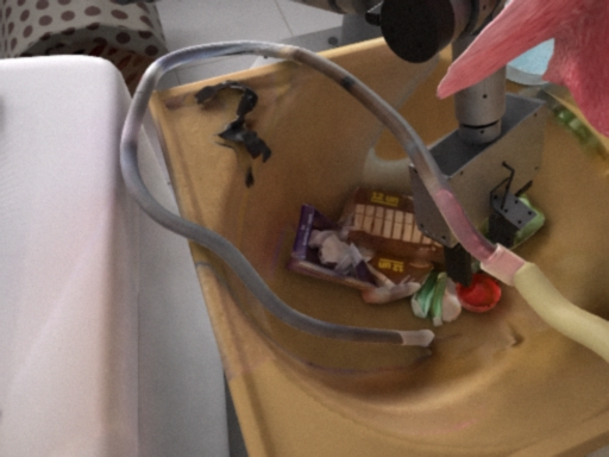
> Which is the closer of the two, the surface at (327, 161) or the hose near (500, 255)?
The hose near (500, 255)
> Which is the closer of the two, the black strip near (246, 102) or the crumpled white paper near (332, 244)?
The black strip
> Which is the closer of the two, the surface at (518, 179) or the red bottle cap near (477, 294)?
The surface at (518, 179)
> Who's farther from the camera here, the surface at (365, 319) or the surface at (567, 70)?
The surface at (365, 319)
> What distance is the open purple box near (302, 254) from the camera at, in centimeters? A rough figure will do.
Around 54 centimeters
